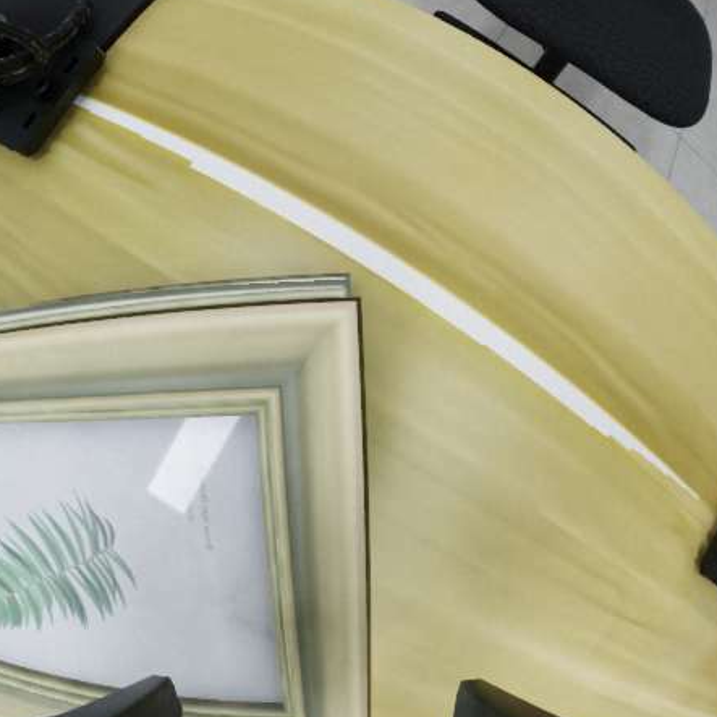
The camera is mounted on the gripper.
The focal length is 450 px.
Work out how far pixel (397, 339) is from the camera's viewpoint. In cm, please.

18.3 centimetres

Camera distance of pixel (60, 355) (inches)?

3.7 inches

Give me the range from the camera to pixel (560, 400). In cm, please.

18.7 centimetres

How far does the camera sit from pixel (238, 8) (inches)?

7.2 inches

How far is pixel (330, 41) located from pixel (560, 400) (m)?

0.203 metres

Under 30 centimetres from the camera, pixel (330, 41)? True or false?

true

